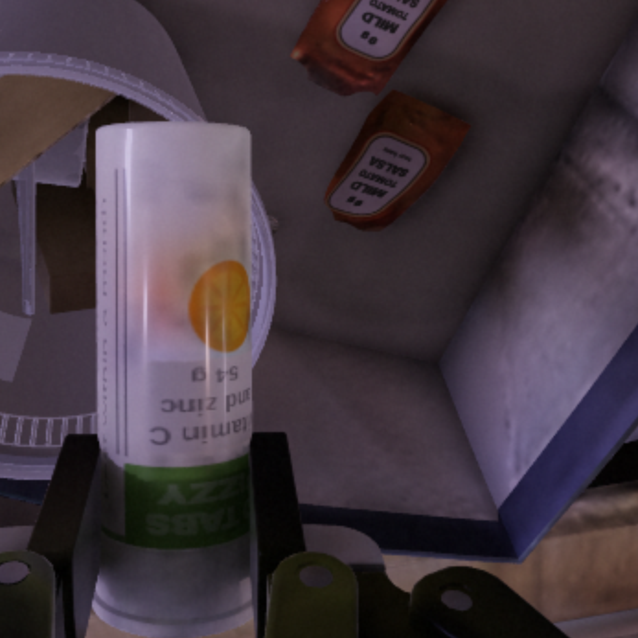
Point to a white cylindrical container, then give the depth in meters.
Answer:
(199, 320), 0.147 meters

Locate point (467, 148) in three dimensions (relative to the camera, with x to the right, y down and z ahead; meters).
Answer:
(0.061, -0.071, 0.365)

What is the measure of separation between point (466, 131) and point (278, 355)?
125 millimetres

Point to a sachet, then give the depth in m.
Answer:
(357, 193), 0.365 m

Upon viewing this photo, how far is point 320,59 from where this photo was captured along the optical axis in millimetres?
328

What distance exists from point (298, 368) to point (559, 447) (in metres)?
0.113

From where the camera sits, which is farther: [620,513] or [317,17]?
[620,513]

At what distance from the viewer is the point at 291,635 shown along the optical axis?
11.1 centimetres

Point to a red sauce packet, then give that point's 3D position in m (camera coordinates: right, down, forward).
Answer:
[379, 37], at (0.022, -0.105, 0.324)

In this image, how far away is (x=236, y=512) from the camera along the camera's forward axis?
0.512 feet

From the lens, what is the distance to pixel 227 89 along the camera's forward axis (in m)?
0.331

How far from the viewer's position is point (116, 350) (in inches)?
5.86

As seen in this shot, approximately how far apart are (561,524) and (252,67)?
0.903 feet

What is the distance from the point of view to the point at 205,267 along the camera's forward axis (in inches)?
5.77

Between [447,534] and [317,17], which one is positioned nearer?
[317,17]

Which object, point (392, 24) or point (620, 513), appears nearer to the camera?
point (392, 24)

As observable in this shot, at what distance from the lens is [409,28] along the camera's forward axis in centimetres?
32.6

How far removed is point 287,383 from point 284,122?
112mm

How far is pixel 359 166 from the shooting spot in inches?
14.08

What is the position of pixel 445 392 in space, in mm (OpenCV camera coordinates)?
(57, 33, 414)
